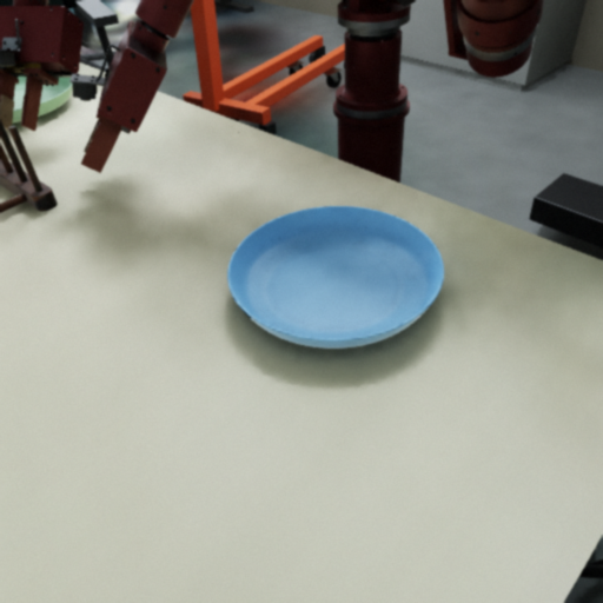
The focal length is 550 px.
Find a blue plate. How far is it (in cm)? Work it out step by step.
Pixel: (365, 259)
Endpoints: (227, 277), (444, 277)
Size in pixels = 444 - 227 = 217 px
Physical size ≈ 19.3 cm
Depth = focal length × physical size / size in pixels = 550 × 19.3 / 217 = 48.9 cm
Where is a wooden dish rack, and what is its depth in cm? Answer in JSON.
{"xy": [11, 172], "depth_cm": 68.0}
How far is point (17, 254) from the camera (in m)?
0.582
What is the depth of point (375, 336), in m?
0.423
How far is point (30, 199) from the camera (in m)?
0.645
